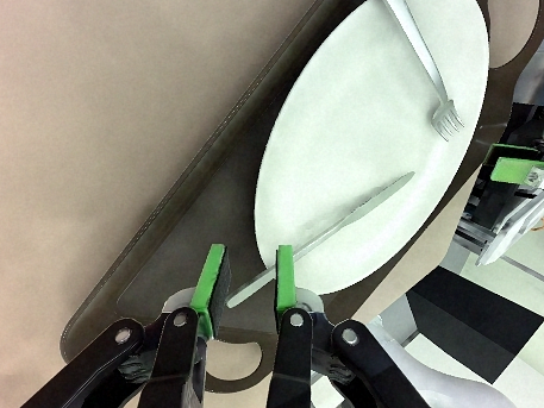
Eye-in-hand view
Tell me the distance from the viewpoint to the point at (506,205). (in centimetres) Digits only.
108.9

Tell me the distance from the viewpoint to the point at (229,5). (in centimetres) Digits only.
11.3

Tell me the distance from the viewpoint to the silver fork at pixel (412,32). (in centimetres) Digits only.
13.3

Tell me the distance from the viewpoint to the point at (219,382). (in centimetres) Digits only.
20.1

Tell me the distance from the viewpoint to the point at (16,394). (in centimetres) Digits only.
15.3

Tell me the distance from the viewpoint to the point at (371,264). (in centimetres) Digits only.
27.7

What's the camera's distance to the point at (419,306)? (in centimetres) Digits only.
100.0

